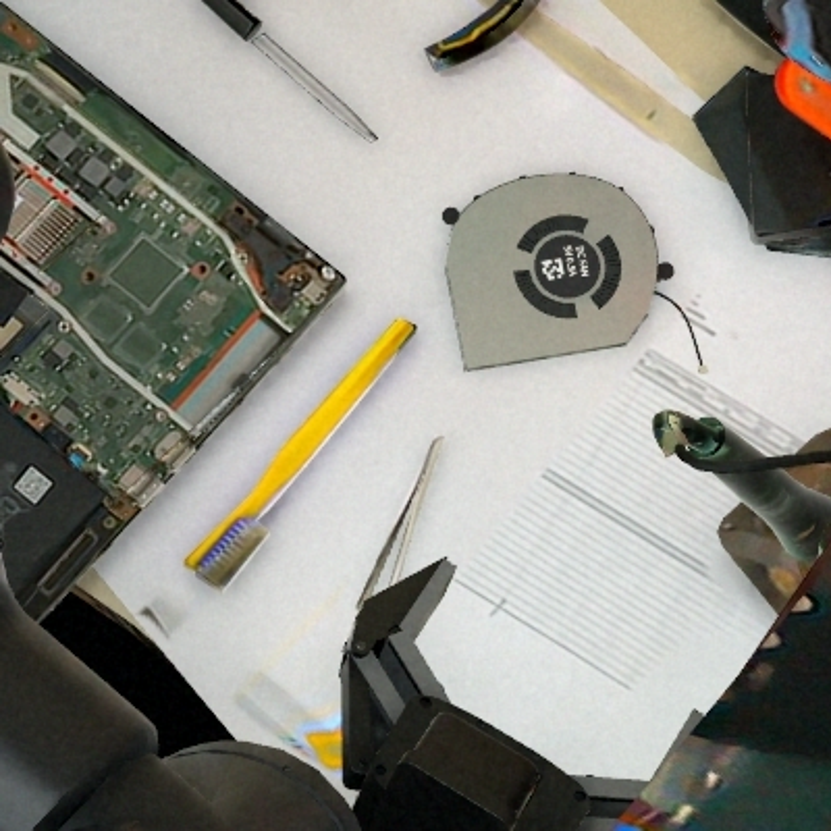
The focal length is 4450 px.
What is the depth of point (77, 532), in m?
1.817
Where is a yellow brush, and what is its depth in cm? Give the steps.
Pixel: (250, 534)
Opposite edges: (201, 579), (417, 328)
Size in pixels = √((417 - 201)² + (579 - 328)²) = 331 px
True size ≈ 13.9 cm
Distance = focal length · true size / size in pixels = 4450 · 13.9 / 331 = 186.9 cm
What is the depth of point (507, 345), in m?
1.869
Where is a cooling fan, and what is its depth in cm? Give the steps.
Pixel: (534, 233)
Opposite edges: (444, 271), (675, 273)
Size in pixels = √((675 - 444)² + (273 - 271)²) = 231 px
True size ≈ 9.8 cm
Distance = focal length · true size / size in pixels = 4450 · 9.8 / 231 = 188.8 cm
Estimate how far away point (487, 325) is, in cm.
187.0
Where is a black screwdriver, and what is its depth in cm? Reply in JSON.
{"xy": [242, 21], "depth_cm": 188.9}
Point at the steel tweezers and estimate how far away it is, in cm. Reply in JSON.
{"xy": [385, 551], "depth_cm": 184.0}
